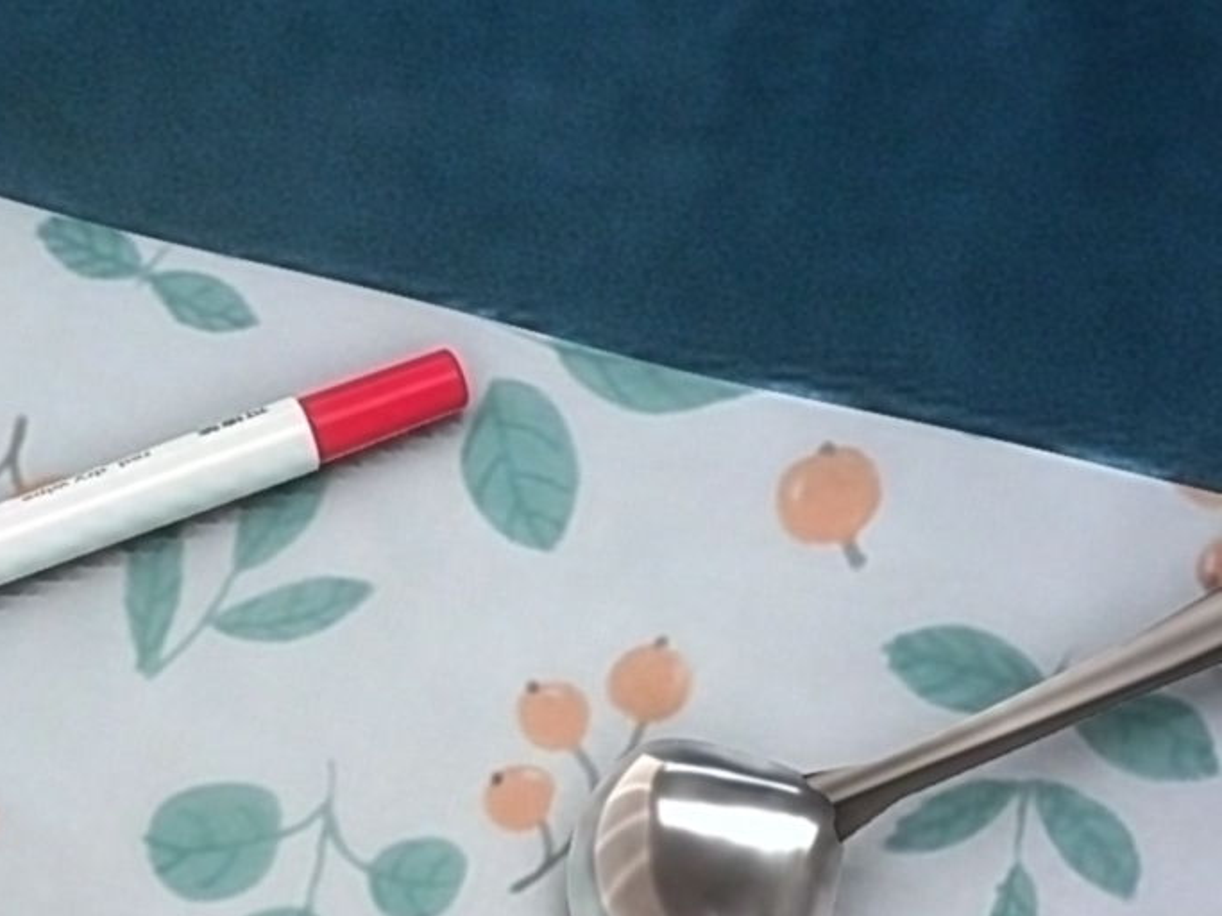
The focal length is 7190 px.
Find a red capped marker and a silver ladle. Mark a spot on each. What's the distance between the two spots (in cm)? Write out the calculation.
Red capped marker: at (242, 471), depth ≈ 162.6 cm
Silver ladle: at (736, 845), depth ≈ 154.8 cm
Difference across the image ≈ 13.7 cm
Depth difference = 162.6 − 154.8 = 7.8 cm
Total distance = √(difference across the image² + depth difference²) = √(13.7² + 7.8²) = 15.8 cm
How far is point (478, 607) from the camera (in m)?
1.625
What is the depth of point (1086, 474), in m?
1.637
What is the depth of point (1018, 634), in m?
1.617
